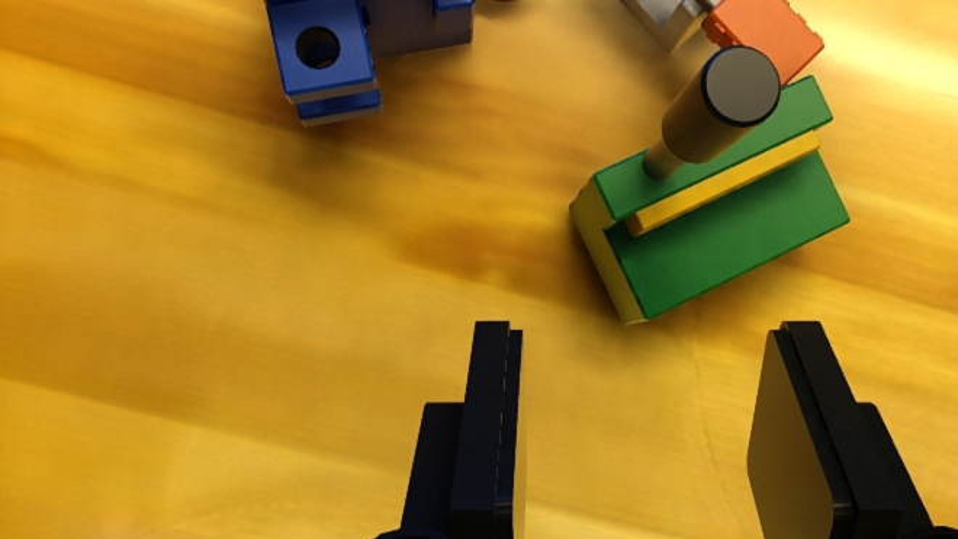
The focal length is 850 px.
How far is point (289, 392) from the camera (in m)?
0.294
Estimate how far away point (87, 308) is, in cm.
28.7
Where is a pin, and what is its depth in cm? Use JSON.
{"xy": [698, 114], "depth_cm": 18.8}
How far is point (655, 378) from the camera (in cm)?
31.0
